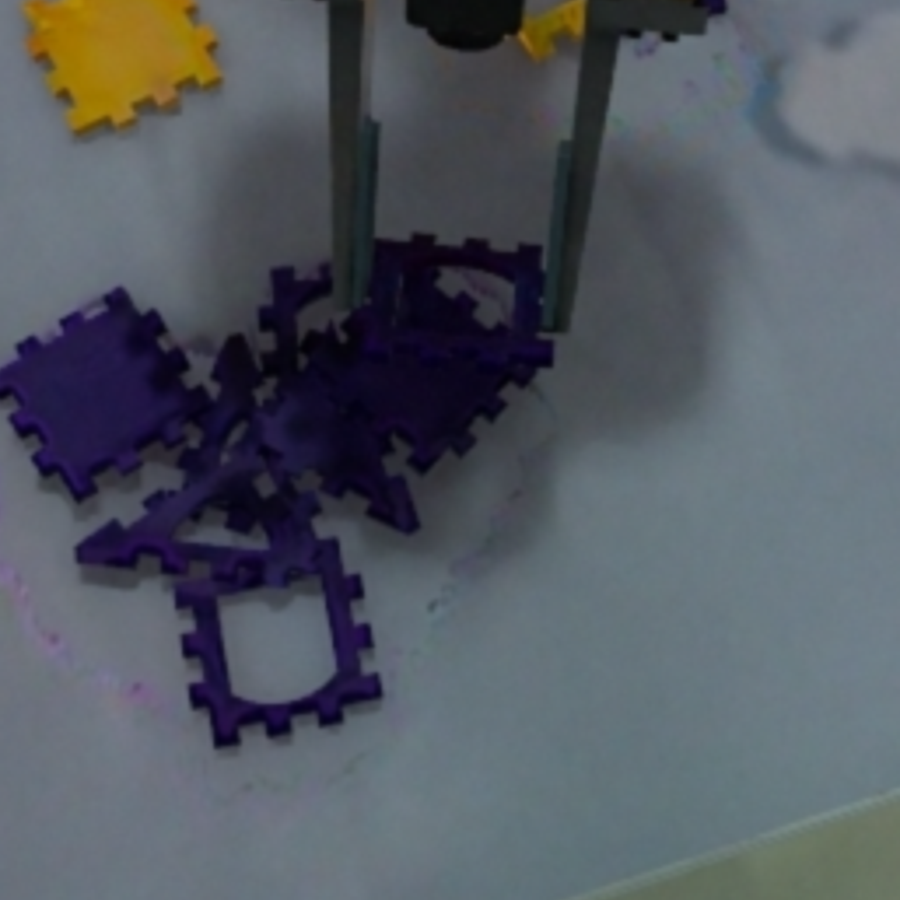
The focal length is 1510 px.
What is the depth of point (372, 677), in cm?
40.9
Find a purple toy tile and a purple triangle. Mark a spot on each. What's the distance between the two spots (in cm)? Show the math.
Purple toy tile: pixel (236, 355), depth ≈ 43.1 cm
Purple triangle: pixel (320, 428), depth ≈ 42.2 cm
Gap in the image plane ≈ 3.3 cm
Depth gap = 43.1 - 42.2 = 0.9 cm
Total distance = √(gap in the image plane² + depth gap²) = √(3.3² + 0.9²) = 3.4 cm
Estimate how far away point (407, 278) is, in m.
0.43
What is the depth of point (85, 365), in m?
0.43
